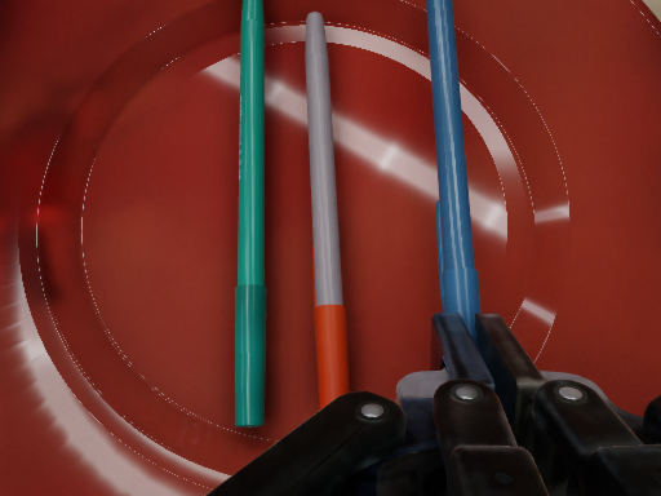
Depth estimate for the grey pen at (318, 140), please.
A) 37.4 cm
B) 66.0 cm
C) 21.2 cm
C)
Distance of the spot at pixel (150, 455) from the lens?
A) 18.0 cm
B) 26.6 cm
A)
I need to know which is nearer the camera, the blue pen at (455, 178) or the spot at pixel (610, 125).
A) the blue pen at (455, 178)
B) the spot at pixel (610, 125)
A)
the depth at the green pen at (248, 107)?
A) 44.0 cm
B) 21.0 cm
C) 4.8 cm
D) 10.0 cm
B)
